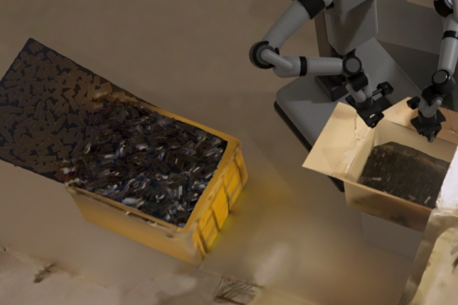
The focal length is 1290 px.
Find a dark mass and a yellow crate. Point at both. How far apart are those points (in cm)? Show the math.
Dark mass: pixel (427, 167), depth: about 465.0 cm
Yellow crate: pixel (141, 228), depth: about 483.2 cm
Difference in the image plane: about 108.6 cm
Depth difference = 483.2 - 465.0 = 18.2 cm
Distance = sqrt(difference in the image plane^2 + depth difference^2) = sqrt(108.6^2 + 18.2^2) = 110.1 cm
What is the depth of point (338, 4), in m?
4.201
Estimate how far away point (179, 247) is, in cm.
483.5
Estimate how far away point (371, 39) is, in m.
5.113
